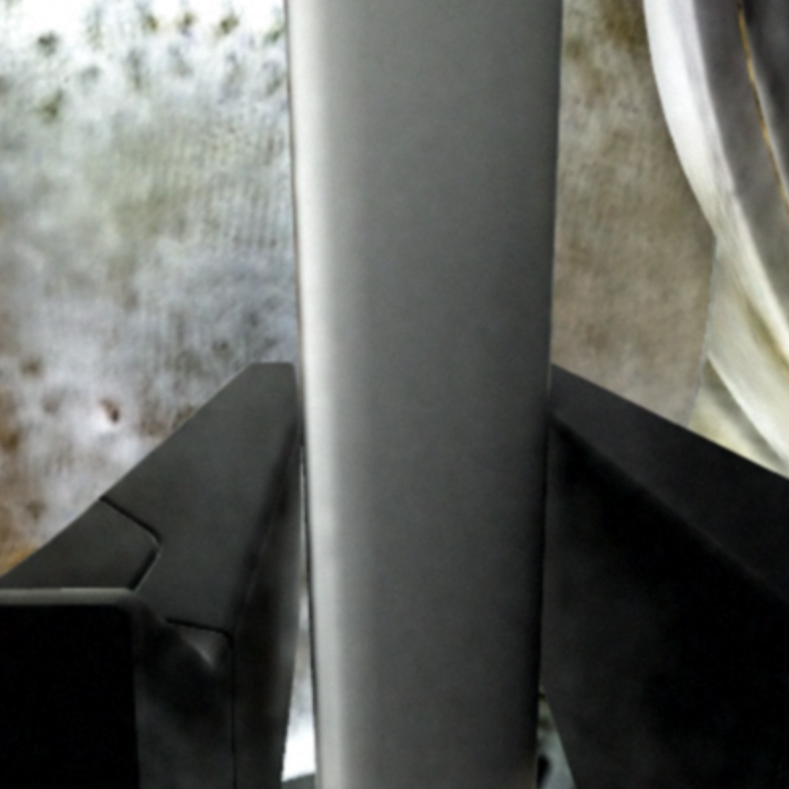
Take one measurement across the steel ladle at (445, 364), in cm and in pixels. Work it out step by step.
Physical span ≈ 1.7 cm
Endpoints: (299, 364), (550, 364)
Span in the image = 550 − 299 = 251 px
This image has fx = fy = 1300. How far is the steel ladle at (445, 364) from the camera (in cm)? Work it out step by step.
Distance = focal length × physical span / span in the image = 1300 × 1.7 / 251 = 8.8 cm
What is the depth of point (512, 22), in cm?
8.7
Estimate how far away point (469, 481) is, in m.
0.090
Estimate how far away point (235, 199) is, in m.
0.341
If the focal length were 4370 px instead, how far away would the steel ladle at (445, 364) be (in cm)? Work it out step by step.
Distance = focal length × physical span / span in the image = 4370 × 1.7 / 251 = 29.6 cm
